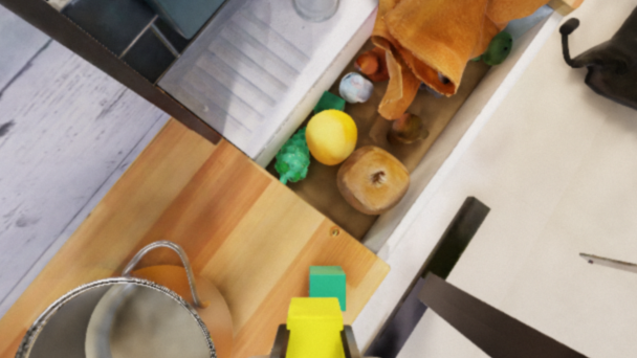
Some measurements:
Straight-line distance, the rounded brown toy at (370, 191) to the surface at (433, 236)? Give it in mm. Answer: roughly 648 millimetres
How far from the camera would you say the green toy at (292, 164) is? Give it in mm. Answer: roughly 305 millimetres
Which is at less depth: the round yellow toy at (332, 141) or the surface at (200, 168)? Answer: the surface at (200, 168)
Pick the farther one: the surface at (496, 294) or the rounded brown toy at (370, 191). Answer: the surface at (496, 294)
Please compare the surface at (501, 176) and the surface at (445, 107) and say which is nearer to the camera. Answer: the surface at (445, 107)
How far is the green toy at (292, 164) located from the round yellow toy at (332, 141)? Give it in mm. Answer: roughly 53 millimetres
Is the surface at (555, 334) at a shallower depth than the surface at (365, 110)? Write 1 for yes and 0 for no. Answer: 0
